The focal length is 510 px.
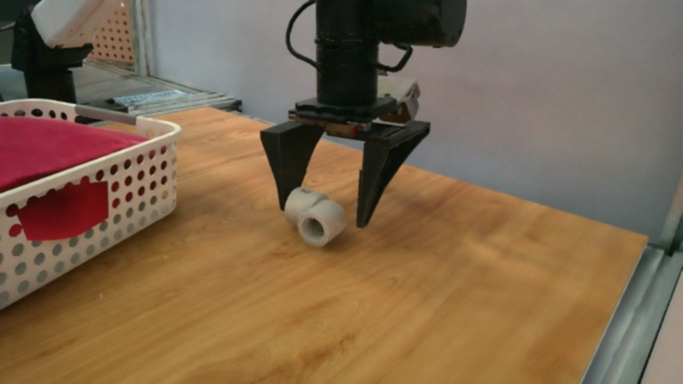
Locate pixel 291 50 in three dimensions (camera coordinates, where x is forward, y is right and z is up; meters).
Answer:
(0.450, -0.045, 0.126)

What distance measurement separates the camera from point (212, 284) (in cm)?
39.2

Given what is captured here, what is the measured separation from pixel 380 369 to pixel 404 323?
5.3 centimetres

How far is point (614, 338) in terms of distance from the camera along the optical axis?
0.388 m

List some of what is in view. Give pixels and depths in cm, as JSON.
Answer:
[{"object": "white plastic basket", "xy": [41, 273], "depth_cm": 38.6}, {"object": "white pipe fitting", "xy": [317, 229], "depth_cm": 46.3}]

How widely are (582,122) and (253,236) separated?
402 millimetres

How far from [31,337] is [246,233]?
0.634ft

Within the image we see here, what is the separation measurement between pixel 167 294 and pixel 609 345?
333 millimetres

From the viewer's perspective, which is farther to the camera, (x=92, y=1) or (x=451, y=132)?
(x=451, y=132)

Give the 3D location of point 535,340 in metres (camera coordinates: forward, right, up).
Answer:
(0.355, 0.137, -0.104)

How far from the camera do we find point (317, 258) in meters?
0.439

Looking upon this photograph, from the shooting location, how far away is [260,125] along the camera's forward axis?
81.4 centimetres

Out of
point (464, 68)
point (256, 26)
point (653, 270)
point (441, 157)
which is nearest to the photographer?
point (653, 270)

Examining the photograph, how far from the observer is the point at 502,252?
1.543 feet

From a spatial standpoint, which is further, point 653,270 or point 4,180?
point 653,270

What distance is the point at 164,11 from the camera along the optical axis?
1048 mm

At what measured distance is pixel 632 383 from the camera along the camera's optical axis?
34.4 cm

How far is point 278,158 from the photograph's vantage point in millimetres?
471
